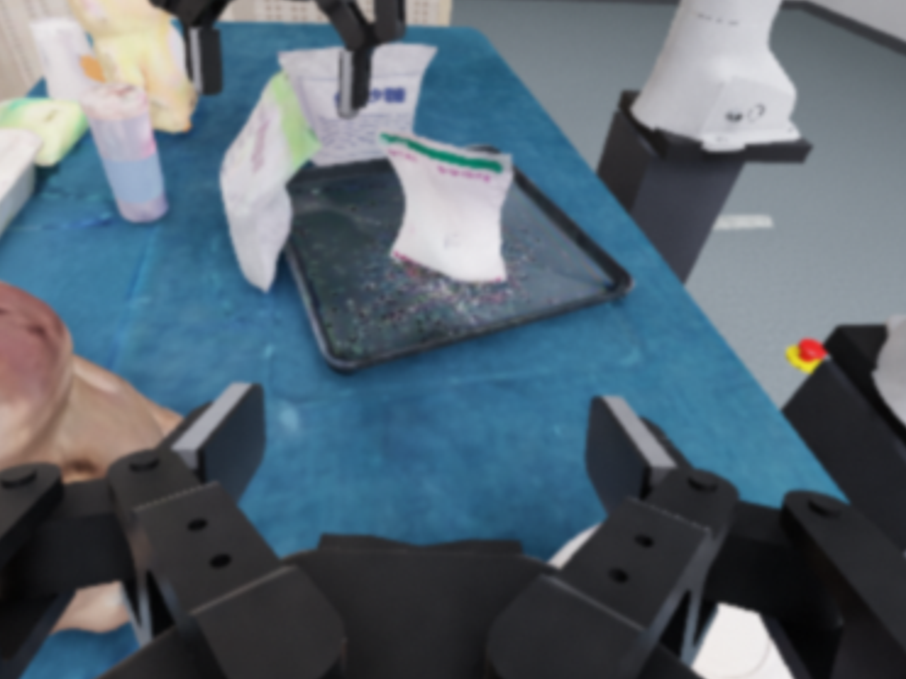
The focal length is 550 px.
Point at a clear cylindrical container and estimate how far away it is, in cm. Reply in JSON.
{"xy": [140, 159], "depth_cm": 49.1}
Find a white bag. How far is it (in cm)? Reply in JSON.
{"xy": [284, 125], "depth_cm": 42.7}
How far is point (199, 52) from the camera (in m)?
0.326
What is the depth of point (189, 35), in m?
0.327
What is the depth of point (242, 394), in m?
0.133
